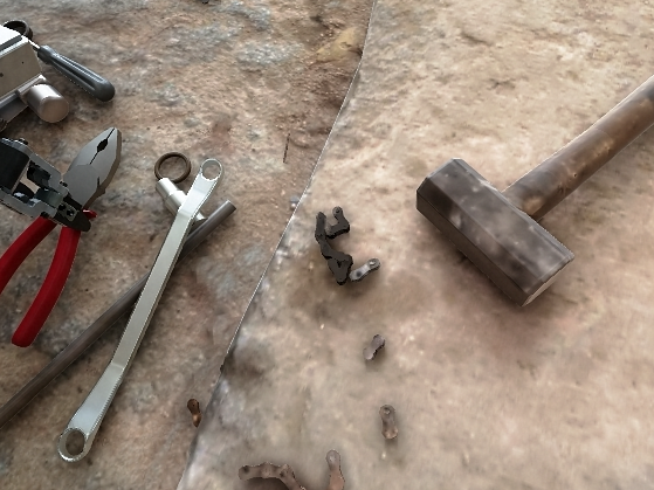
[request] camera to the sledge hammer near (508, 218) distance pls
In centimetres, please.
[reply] 30.1cm
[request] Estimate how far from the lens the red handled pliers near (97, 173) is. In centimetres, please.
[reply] 40.9cm
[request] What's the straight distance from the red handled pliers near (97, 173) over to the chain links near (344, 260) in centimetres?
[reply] 23.4cm
